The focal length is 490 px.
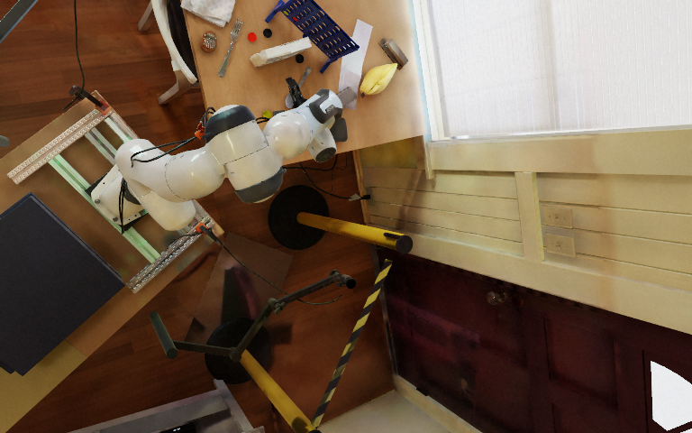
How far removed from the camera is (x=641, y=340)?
1503 mm

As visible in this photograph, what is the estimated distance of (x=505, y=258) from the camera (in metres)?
1.899

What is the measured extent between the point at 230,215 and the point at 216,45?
1027 mm

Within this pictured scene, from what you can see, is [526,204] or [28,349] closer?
[28,349]

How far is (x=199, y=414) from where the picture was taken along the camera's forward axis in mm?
2333

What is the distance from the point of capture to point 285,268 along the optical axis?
264.6cm

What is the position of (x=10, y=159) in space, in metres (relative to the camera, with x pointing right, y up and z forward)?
(-0.980, 0.167, 1.427)

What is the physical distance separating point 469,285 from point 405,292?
58.9cm

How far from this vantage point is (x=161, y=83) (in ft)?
7.476

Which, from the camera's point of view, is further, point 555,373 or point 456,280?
point 456,280

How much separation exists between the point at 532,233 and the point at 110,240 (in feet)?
4.700

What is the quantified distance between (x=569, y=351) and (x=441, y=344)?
2.660 feet

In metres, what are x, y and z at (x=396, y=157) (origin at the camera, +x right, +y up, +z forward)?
(0.254, 0.294, 2.433)

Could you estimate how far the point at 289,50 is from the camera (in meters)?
1.608

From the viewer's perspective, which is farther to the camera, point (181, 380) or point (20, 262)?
point (181, 380)

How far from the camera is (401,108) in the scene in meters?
2.023

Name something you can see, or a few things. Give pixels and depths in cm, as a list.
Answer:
- yellow banana [372,83]: 188.2 cm
- white paper [361,30]: 190.3 cm

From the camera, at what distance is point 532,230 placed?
5.691 ft
